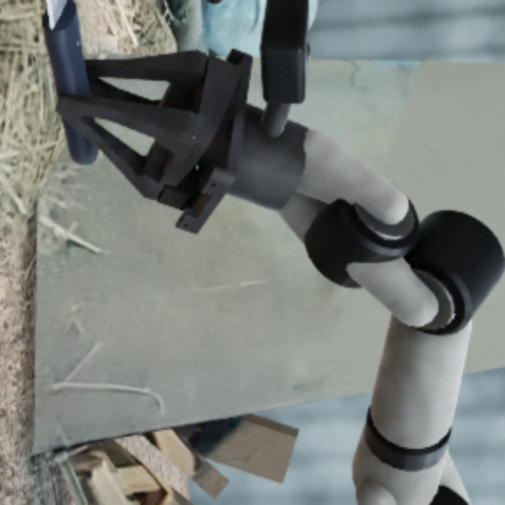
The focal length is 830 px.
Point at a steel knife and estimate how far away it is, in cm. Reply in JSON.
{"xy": [65, 74], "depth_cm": 46.0}
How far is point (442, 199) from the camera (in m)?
1.268
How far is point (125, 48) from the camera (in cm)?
134.6
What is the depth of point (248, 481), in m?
2.112
